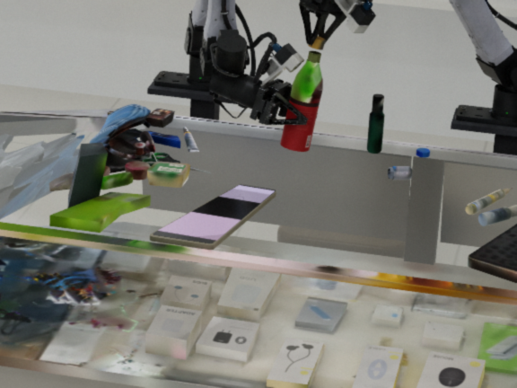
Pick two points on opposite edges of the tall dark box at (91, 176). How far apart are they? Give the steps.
Real size ≈ 5.3 cm
Edge pixels: (73, 172), (102, 179)
Apparent size = √((102 − 73)² + (179 − 172)²) = 30 px
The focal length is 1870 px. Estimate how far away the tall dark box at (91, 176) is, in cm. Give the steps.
Distance from the camera = focal length × real size / apparent size = 1870 × 5.3 / 30 = 330.4 cm
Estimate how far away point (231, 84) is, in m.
3.551
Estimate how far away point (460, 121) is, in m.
3.712
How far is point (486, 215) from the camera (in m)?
3.233
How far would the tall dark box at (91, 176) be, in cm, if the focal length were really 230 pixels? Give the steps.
Distance from the camera = focal length × real size / apparent size = 230 × 5.3 / 30 = 40.6 cm
